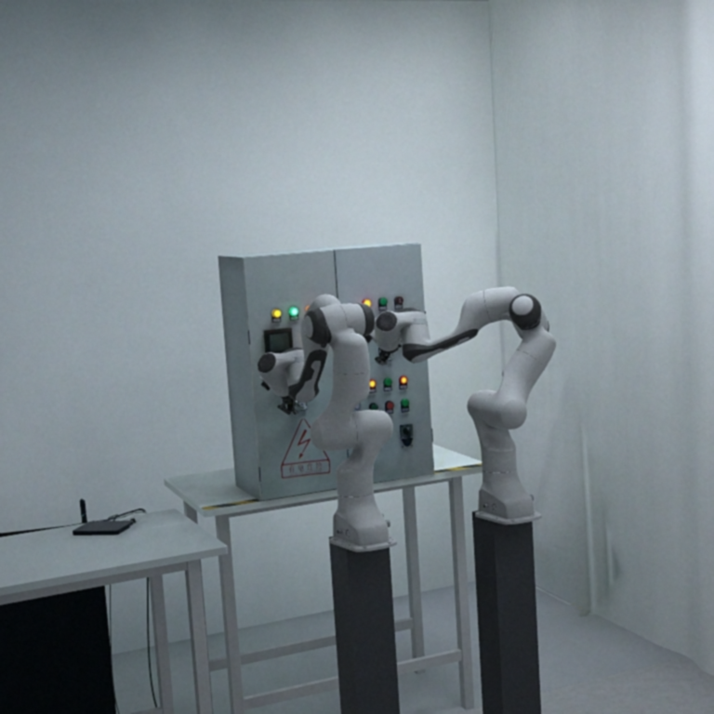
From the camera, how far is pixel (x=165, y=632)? 4.41 metres
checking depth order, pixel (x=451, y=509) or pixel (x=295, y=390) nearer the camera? pixel (x=295, y=390)
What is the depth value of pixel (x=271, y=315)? 4.26 metres
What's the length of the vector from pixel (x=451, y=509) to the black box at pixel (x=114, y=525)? 1.31 metres
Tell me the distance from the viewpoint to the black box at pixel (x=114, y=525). 4.22 metres
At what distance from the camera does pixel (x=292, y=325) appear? 4.30 metres
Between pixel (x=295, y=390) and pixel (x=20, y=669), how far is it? 1.44 metres
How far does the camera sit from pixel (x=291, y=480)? 4.35 metres
